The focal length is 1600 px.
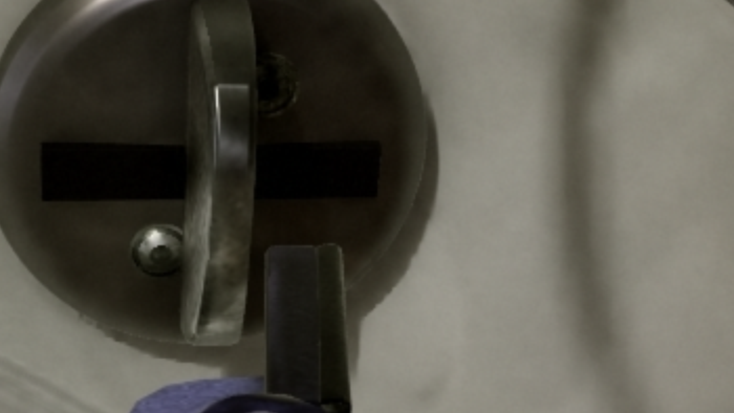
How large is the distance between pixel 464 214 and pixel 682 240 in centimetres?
3.6

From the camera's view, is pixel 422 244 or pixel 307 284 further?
pixel 422 244

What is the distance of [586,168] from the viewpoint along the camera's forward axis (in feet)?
0.800

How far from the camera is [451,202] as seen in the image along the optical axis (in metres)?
0.242

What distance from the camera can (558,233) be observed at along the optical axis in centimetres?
24.8

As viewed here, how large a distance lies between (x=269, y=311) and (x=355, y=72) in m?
0.077

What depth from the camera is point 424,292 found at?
249mm

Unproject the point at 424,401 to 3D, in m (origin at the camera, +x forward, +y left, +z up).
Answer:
(0.259, -0.009, -0.031)

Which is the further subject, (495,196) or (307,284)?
(495,196)

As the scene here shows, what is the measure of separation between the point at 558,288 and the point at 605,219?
13 mm

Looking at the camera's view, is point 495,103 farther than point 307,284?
Yes

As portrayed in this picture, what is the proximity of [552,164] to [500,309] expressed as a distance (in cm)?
2.6

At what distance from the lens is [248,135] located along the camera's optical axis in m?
0.195

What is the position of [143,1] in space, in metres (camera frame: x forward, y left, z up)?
(0.209, 0.029, 0.027)

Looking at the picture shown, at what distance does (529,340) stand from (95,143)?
8.1cm

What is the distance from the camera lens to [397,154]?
0.742ft

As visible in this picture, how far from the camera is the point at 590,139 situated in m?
0.242

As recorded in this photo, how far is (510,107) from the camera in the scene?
23.7 cm

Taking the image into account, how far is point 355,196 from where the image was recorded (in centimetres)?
22.6

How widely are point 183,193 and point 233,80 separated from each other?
0.098 ft

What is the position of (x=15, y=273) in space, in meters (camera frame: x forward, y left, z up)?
(0.234, 0.052, -0.010)
